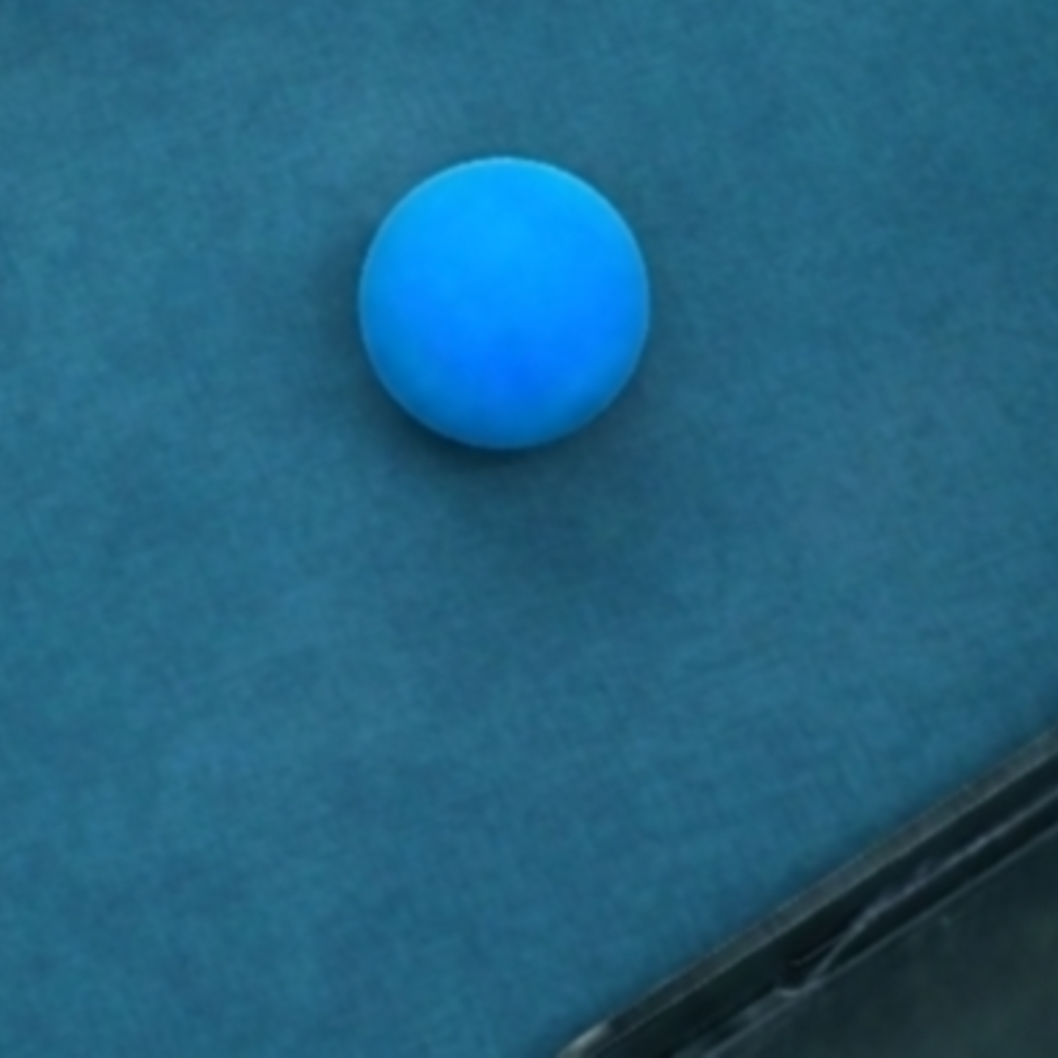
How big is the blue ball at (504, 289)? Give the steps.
True span ~ 6.3 cm
Edge pixels: (504, 158), (504, 447)
Span in pixels = 447 - 158 = 289 px
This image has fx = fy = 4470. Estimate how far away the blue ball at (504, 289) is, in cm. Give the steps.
Distance = focal length * true span / span in pixels = 4470 * 6.3 / 289 = 97.4 cm
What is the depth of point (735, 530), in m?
0.984
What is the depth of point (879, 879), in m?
0.907
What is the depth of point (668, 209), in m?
1.028
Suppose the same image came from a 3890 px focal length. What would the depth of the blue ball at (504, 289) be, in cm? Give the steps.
Distance = focal length * true span / span in pixels = 3890 * 6.3 / 289 = 84.8 cm
